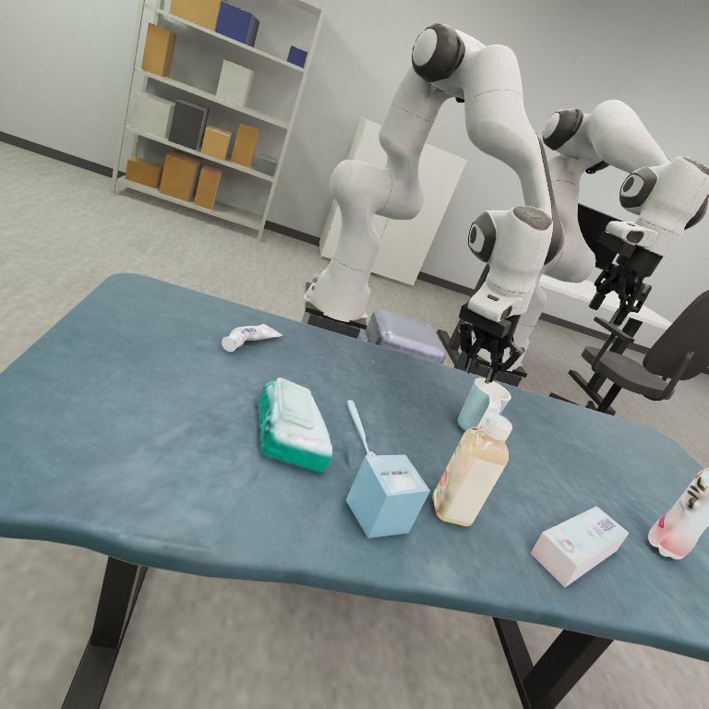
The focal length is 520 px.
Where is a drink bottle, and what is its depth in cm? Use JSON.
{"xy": [484, 457], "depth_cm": 73.7}
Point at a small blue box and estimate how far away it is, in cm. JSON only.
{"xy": [386, 489], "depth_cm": 67.5}
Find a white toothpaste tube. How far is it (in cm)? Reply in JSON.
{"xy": [263, 330], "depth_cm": 110.8}
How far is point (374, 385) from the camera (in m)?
1.11
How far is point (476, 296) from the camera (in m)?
0.93
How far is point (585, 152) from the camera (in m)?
1.37
